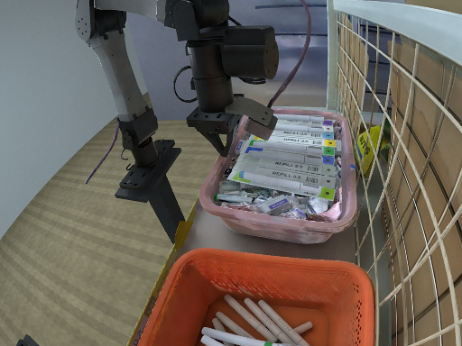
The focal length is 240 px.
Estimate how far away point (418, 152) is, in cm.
21.5
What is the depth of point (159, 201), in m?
0.66
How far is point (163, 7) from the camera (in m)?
0.26
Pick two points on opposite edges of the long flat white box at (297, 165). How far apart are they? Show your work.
Physical size ≈ 18.3 cm
Endpoints: (238, 157), (334, 171)
Size in the image = √((334 − 238)² + (171 − 157)²) = 97 px
